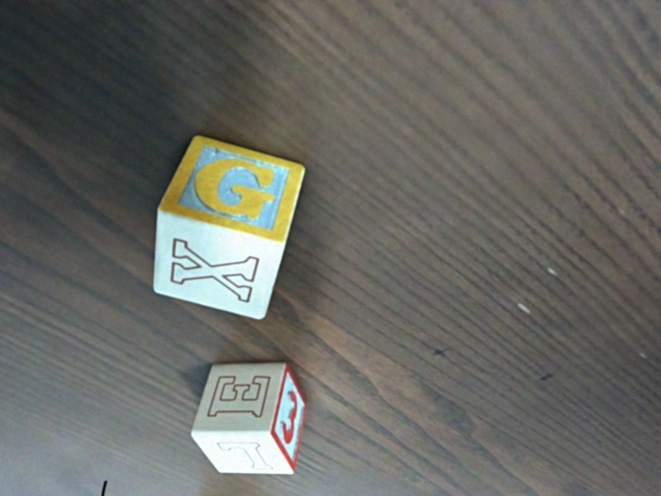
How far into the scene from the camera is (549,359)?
0.20 metres

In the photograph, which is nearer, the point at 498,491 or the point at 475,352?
the point at 475,352

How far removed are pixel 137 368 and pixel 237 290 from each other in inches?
4.38

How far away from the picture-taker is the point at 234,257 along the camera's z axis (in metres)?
0.14

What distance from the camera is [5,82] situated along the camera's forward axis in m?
0.15

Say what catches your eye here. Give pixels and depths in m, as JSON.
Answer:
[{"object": "white block", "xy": [233, 264], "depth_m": 0.144}]

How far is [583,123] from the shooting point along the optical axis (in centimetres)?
13.9

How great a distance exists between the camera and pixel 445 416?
9.26 inches

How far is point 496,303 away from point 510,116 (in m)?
0.07

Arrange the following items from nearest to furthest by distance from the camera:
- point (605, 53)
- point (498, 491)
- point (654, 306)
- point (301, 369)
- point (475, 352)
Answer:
point (605, 53) → point (654, 306) → point (475, 352) → point (301, 369) → point (498, 491)

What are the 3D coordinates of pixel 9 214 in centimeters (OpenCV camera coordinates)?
(-9.9, -1.0, 18.6)

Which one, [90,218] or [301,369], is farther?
[301,369]

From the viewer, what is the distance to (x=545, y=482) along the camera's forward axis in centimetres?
26.3

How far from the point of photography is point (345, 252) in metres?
0.18

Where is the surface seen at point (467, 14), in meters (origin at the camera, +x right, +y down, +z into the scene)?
(0.028, -0.048, 0.124)

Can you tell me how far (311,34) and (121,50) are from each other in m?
0.04

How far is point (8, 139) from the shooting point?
16.5 cm

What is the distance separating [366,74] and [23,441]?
271 mm
